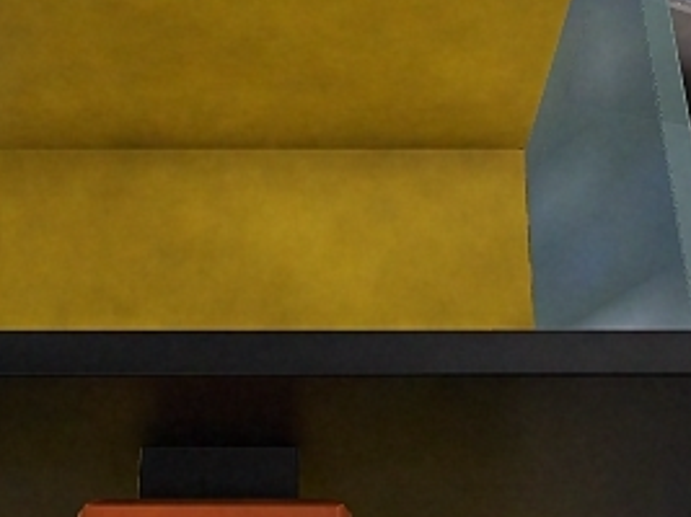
Point (76,42) nearer to the lens than point (133,358)?
[A] No
[B] Yes
Answer: A
What is the distance between the camera and point (544,381)?
[A] 277 mm
[B] 69 mm
[C] 139 mm
[D] 552 mm
Answer: B
What's the 3D distance point (133,358) to point (637,492)?
[A] 91 mm
[B] 140 mm
[C] 59 mm
[D] 38 mm
Answer: D
Length of the straight line joining point (322,440) and point (544,381)?
[A] 15 mm
[B] 57 mm
[C] 30 mm
Answer: A
I want to know how far point (322,440) is from the camera.
[A] 35 mm
[B] 77 mm
[C] 7 mm
[D] 16 mm
Answer: B
From the viewpoint of this shot, is point (143,497) under 100 mm away?
[A] No
[B] Yes
Answer: B
Tell me the distance between the camera and point (213,438).
[A] 111 mm
[B] 76 mm
Answer: B
